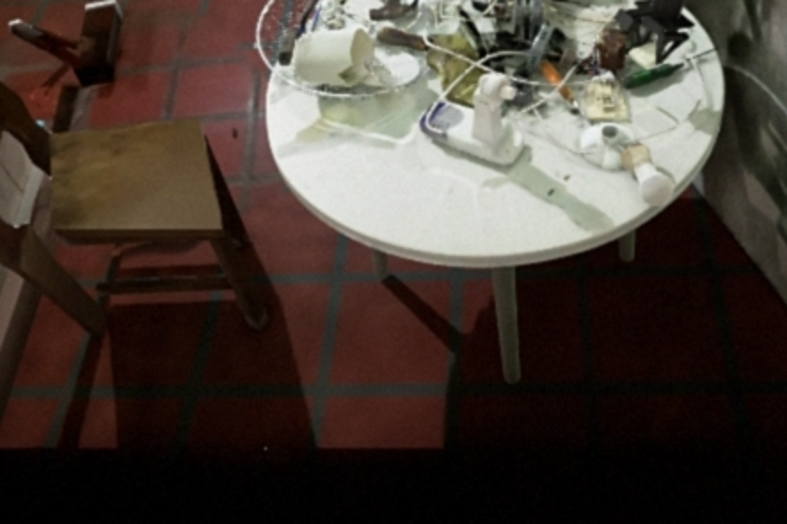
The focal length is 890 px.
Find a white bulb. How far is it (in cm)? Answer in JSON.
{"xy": [638, 157], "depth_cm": 162.7}
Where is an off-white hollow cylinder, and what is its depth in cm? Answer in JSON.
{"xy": [345, 54], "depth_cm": 178.2}
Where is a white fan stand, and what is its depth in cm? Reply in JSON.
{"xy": [473, 135], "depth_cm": 170.8}
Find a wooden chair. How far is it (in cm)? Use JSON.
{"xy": [123, 205], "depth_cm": 206.9}
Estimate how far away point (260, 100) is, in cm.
295.0
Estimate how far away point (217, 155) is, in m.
2.797
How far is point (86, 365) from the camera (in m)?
2.325
